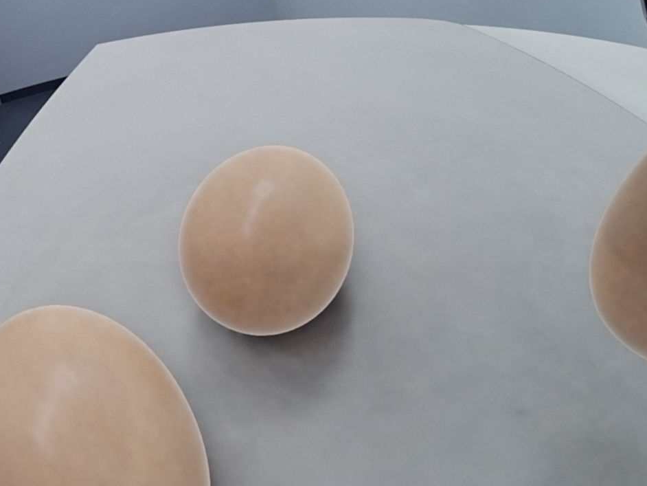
[INFO] farther from camera (pixel (413, 41) vs the loose brown egg at (264, 269)): pixel (413, 41)
[INFO] range the loose brown egg at (264, 269) to pixel (581, 259) (cm): 10.4
[INFO] sensor-to-pixel (205, 108) distance (cm): 19.9
[INFO] pixel (413, 41) to pixel (404, 272) dist (cm): 26.2
[INFO] estimated 3D distance, pixel (42, 124) to pixel (205, 108) (cm): 10.3
[INFO] camera range to pixel (42, 124) (cm): 19.5
